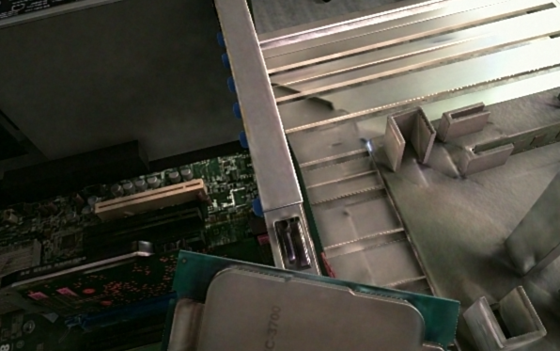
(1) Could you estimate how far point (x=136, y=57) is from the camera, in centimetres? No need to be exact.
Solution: I'd say 29 cm.
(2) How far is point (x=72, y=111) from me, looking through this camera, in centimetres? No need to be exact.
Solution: Somewhere near 32 cm.
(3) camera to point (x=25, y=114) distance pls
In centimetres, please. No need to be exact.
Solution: Around 31 cm.
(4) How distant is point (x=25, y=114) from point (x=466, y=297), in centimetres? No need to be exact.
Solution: ~34 cm
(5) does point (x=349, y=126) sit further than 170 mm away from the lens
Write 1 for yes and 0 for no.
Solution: 1
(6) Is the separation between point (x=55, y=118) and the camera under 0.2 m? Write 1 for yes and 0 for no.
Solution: 0
